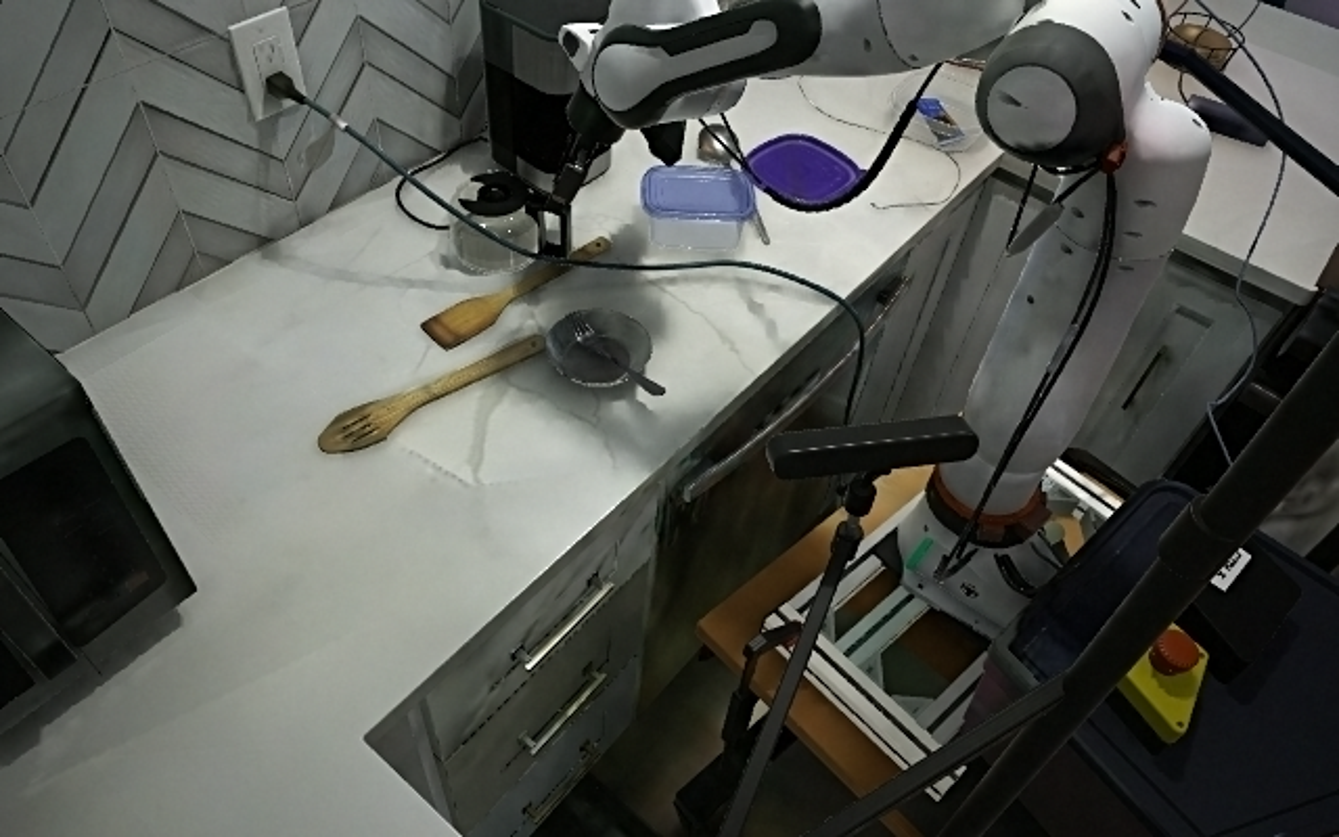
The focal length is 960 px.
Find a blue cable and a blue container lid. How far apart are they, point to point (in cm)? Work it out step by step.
Blue cable: at (314, 151), depth ~ 120.6 cm
Blue container lid: at (712, 187), depth ~ 135.2 cm
Difference across the image ~ 50.9 cm
Depth difference = 135.2 - 120.6 = 14.6 cm
Total distance = sqrt(difference across the image**2 + depth difference**2) = sqrt(50.9**2 + 14.6**2) = 53.0 cm
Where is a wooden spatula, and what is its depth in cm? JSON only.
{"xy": [448, 335], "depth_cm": 120.7}
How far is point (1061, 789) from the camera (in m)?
0.984
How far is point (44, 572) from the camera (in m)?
0.760
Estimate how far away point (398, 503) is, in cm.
104.3
